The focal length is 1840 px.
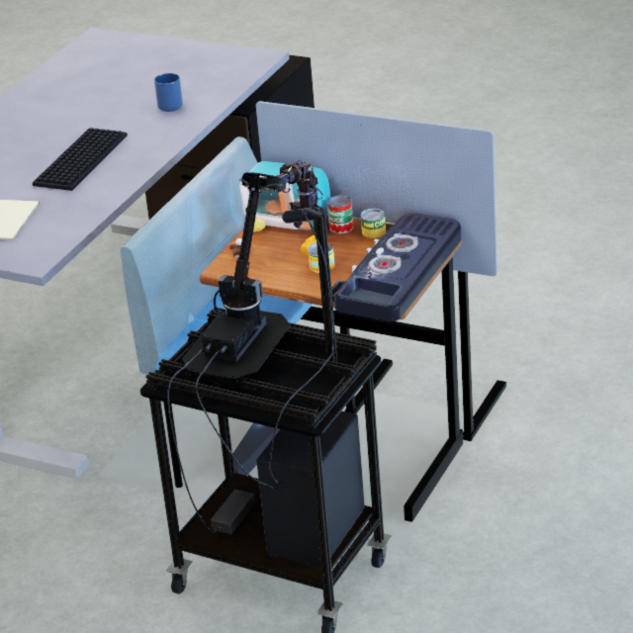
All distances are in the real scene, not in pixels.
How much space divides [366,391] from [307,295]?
31.6 cm

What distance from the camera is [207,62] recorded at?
593.3cm

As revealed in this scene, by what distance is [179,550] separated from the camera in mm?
4769

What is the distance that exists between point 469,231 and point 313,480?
913 millimetres

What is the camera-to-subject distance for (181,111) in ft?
18.492

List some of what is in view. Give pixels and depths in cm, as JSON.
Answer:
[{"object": "black computer keyboard", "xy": [68, 162], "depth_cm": 535.0}, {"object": "dark toy stove", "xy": [371, 295], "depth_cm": 466.7}, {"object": "desk mug", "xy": [166, 91], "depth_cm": 559.9}]

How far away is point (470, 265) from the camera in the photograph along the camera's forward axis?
4.975 metres

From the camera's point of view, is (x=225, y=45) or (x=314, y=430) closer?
(x=314, y=430)

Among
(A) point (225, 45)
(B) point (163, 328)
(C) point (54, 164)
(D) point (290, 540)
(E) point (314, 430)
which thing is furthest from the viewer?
(A) point (225, 45)

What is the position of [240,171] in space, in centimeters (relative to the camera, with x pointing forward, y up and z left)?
(520.8, 41.0, 21.4)

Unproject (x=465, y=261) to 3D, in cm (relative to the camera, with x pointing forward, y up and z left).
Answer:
(497.5, 14.8, -40.2)

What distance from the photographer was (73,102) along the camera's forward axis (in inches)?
226.39

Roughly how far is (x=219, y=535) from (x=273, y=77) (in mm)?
1915

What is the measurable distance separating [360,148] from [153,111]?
38.14 inches

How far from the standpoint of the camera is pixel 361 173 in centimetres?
496.7

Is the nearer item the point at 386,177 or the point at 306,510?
the point at 306,510

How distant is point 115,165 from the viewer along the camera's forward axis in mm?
5355

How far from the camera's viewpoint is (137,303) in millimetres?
4829
